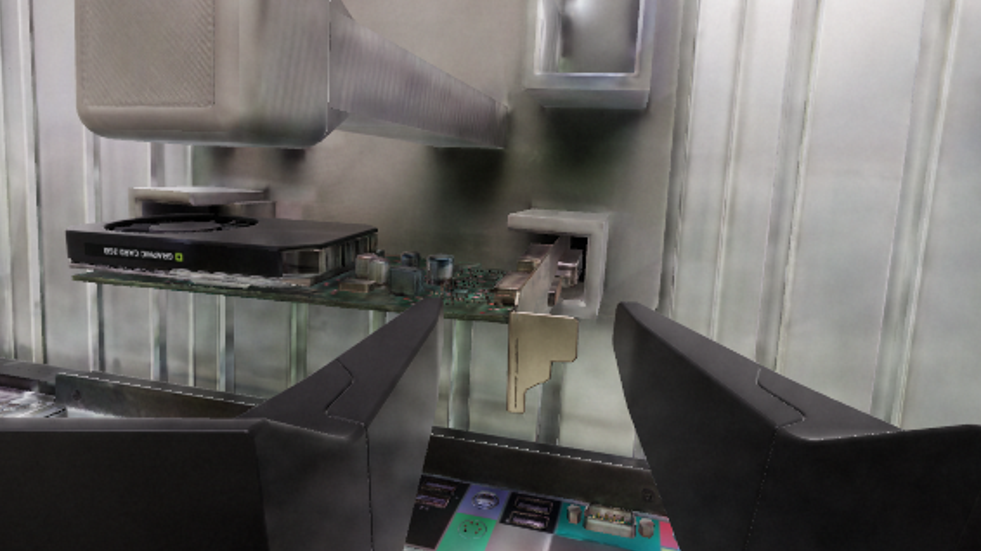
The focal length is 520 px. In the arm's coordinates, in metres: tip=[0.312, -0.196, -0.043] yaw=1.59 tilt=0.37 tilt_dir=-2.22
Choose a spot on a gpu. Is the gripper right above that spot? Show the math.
Gpu: pixel (475, 291)
Where the gripper would land: (549, 296)
Gap right in the image: about -0.025 m
Gap up in the image: about -0.004 m
Image right, in the arm's axes = (cos(yaw), sin(yaw)) = (cos(1.59), sin(1.59)) = (-0.019, 1.000)
Image up, in the arm's axes = (-sin(yaw), cos(yaw)) = (-1.000, -0.019)
Move = gap right * image right + gap up * image up = -0.025 * (-0.019, 1.000) + (-0.004) * (-1.000, -0.019) = (0.004, -0.025) m
New position = tip + move = (0.312, -0.196) + (0.004, -0.025) = (0.316, -0.221) m
Distance to move = sqrt(0.004^2 + (-0.025)^2) = 0.025 m
Lined up (within 0.02 m)? 0.025 >= 0.02, so no
